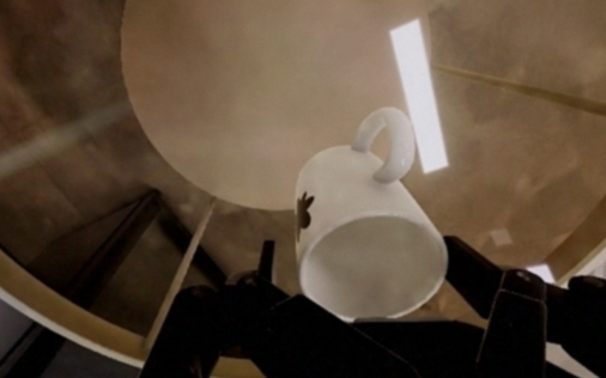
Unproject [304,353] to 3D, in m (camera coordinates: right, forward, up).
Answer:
(0.000, 0.094, -0.051)

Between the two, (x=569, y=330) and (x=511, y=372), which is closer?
(x=511, y=372)

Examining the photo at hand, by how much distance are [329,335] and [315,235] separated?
2.26 inches

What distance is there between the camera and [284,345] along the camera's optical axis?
8.8cm

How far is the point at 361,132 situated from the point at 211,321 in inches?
5.16

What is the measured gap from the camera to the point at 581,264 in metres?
0.274

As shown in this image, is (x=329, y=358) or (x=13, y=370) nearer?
(x=329, y=358)

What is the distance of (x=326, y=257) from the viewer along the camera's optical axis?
0.632 feet

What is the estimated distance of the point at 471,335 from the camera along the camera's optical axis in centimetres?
8.7

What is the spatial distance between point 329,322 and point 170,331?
0.150 feet

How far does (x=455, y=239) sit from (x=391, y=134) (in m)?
0.061

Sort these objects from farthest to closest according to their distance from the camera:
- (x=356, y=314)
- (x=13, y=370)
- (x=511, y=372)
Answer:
(x=13, y=370) → (x=356, y=314) → (x=511, y=372)

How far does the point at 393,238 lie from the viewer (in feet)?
0.633

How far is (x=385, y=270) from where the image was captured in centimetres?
18.2

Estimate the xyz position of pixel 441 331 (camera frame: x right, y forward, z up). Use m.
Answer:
(0.039, 0.089, -0.041)

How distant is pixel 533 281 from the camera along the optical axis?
4.29 inches

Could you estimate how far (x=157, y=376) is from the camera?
0.231 ft
